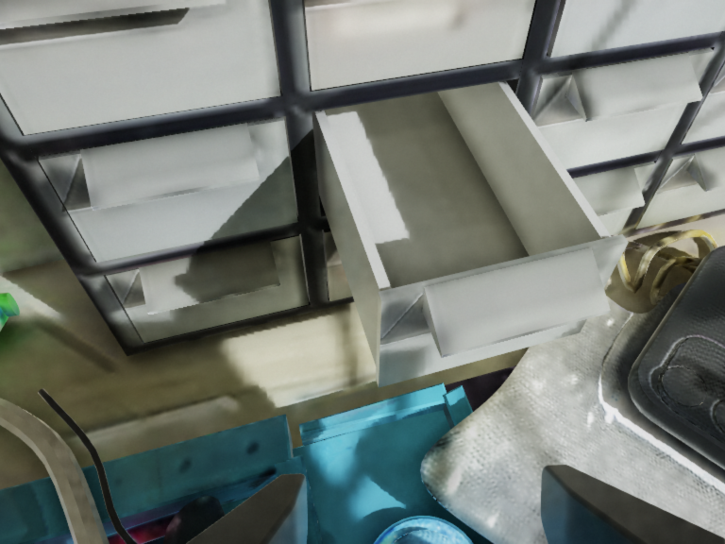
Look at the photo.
Q1. What move in the gripper's own frame would carry the fingertips to the tangled rubber bands @ [682, 261] (centimetres)?
A1. right: 8.8 centimetres; up: 2.9 centimetres; forward: 8.6 centimetres

Q2. Approach-axis distance from fingertips to point [86, 221], please. Answer in centimetres.
A2. about 3.4 centimetres

Q3. how far should the hand go to the side and up or down to be in front of point [86, 221]
Answer in centimetres.
A3. left: 6.8 centimetres; up: 4.6 centimetres

